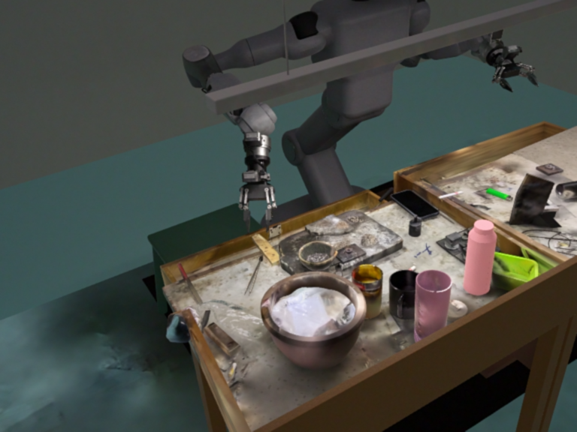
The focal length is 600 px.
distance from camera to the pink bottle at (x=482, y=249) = 1.38 m
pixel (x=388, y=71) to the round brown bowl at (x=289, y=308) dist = 1.03 m
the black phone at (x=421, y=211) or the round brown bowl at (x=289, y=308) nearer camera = The round brown bowl
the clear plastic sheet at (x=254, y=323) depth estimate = 1.41 m
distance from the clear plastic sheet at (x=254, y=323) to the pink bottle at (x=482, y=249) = 0.56 m
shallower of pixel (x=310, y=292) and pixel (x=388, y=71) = Pixel (x=310, y=292)
